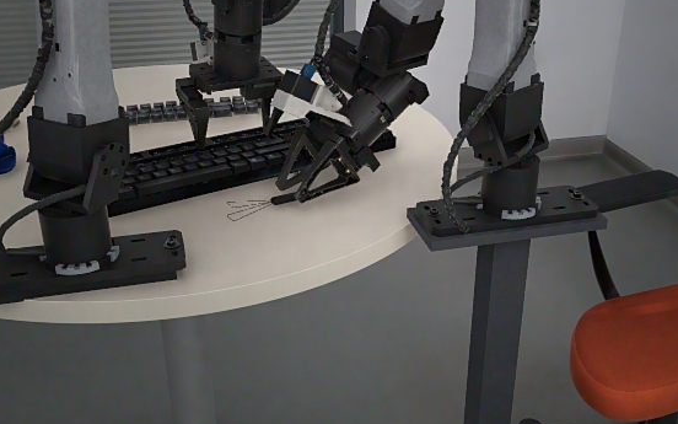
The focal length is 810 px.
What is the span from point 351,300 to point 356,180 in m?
1.202

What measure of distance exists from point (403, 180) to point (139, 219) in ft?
1.073

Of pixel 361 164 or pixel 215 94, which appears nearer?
pixel 361 164

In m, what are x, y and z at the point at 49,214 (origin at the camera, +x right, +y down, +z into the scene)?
(-0.269, 0.002, 0.763)

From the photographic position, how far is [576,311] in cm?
207.3

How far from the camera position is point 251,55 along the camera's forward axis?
0.963m

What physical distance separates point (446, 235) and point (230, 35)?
346 millimetres

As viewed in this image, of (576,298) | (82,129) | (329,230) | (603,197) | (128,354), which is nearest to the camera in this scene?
(82,129)

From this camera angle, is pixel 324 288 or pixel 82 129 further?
pixel 324 288

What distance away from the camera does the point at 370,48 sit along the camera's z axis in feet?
3.045

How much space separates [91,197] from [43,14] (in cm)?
16.5

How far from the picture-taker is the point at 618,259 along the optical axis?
2.311 m

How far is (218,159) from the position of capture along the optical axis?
1.020 metres

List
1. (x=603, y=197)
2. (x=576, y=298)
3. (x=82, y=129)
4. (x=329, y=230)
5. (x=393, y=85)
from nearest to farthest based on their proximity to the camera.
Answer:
(x=82, y=129) < (x=329, y=230) < (x=393, y=85) < (x=603, y=197) < (x=576, y=298)

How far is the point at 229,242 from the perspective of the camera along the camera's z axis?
878 mm

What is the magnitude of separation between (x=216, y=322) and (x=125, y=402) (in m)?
0.340

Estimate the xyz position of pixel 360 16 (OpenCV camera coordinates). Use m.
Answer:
(0.071, -0.638, 2.631)

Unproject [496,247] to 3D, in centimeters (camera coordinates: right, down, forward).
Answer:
(17.7, 4.0, 90.1)

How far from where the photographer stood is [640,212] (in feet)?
8.493

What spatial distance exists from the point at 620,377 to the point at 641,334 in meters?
0.128

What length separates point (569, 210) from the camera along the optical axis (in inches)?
35.21

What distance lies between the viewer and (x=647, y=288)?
7.124 feet
